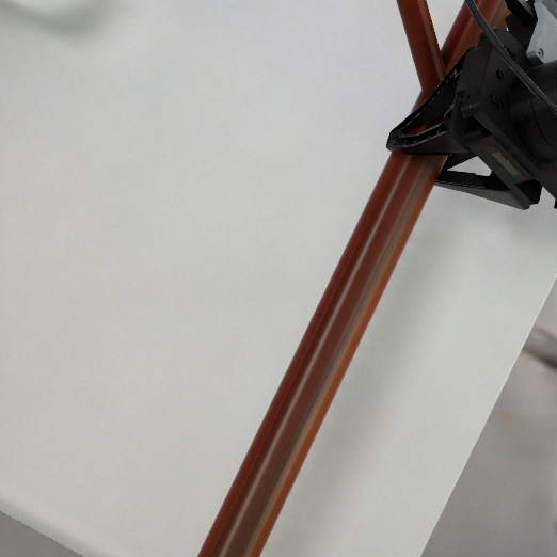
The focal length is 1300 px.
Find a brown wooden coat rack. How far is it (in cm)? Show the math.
Position in the image: (242, 527)
Opposite edges: (291, 361), (340, 384)
Size in pixels = sqrt((340 - 291)**2 + (384 - 361)**2) = 54 px
Physical size ~ 3.2 cm
Depth = focal length * physical size / size in pixels = 1300 * 3.2 / 54 = 77.0 cm
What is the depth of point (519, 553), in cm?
151.2
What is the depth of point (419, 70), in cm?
81.9
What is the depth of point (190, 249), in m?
0.87
